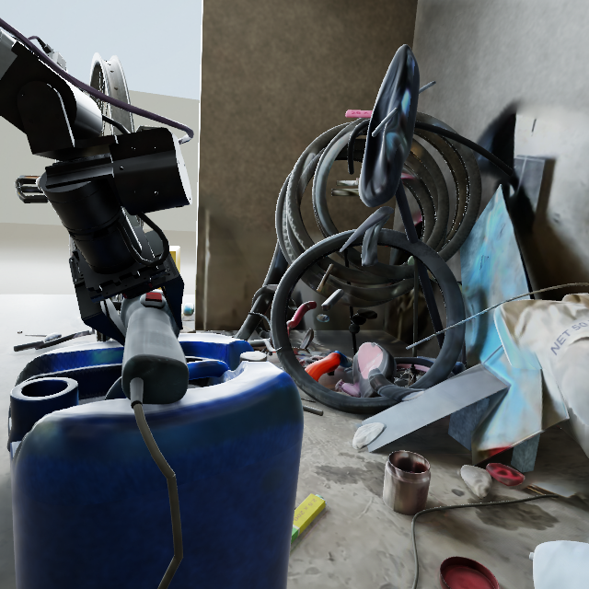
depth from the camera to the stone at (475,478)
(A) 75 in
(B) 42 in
(B)

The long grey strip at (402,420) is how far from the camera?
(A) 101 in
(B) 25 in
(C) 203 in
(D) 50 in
(D)

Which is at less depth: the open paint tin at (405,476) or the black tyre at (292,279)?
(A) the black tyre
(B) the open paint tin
(B)

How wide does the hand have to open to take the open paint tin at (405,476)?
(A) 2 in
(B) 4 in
(B)

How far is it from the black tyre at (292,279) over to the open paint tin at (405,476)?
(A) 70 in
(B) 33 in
(B)

